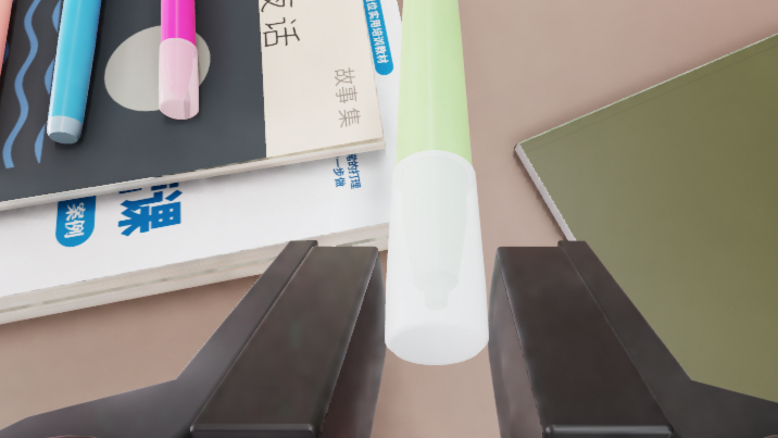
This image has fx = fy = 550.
1. you need to point at the green marker located at (422, 46) - up or down in your camera picture?
In this camera frame, the fingers aim at the green marker located at (422, 46) once they move up.
2. From the tips of the fingers, how far forward along the approach axis is the green marker located at (422, 46)? Round it.
The green marker located at (422, 46) lies ahead of the gripper tips, along the gripper axis, by 3 cm.
